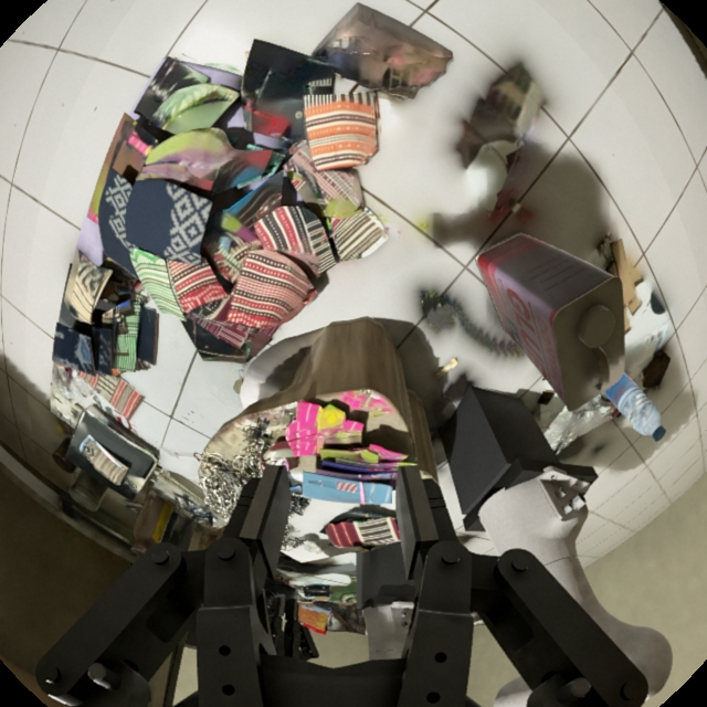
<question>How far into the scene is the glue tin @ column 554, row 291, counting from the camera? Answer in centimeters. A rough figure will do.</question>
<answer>30 cm</answer>
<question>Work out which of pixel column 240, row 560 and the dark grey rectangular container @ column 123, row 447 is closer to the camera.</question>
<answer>pixel column 240, row 560</answer>
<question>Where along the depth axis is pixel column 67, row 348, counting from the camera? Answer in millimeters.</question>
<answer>434 mm</answer>
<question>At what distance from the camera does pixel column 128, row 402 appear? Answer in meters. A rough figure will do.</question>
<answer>0.62 m</answer>
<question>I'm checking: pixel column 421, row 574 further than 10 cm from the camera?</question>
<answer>nope</answer>
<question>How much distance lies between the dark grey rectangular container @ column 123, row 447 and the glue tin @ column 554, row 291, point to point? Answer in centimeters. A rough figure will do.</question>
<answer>92 cm</answer>
